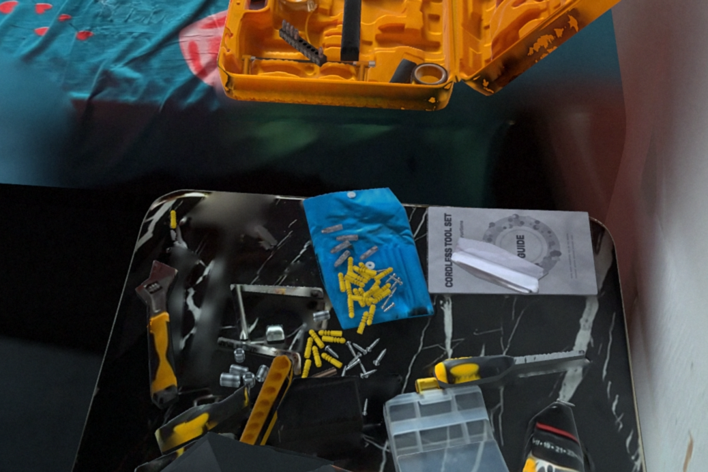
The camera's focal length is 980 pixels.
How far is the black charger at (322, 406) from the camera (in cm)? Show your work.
Actual size ≈ 7.8 cm
Opposite edges: (276, 411), (361, 402)
Apparent size = √((361 − 276)² + (411 − 402)²) = 85 px
Distance from the camera = focal length × actual size / apparent size = 980 × 7.8 / 85 = 89.9 cm
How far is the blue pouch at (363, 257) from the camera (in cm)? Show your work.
Actual size ≈ 10.7 cm
Opposite edges: (319, 269), (415, 245)
Apparent size = √((415 − 319)² + (269 − 245)²) = 99 px
Distance from the camera = focal length × actual size / apparent size = 980 × 10.7 / 99 = 105.9 cm
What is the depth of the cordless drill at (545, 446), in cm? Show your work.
Actual size ≈ 5.3 cm
Opposite edges: (523, 446), (580, 446)
Apparent size = 580 − 523 = 57 px
Distance from the camera = focal length × actual size / apparent size = 980 × 5.3 / 57 = 91.1 cm
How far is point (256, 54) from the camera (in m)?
1.24
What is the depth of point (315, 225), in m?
1.07
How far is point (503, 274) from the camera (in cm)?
103.9
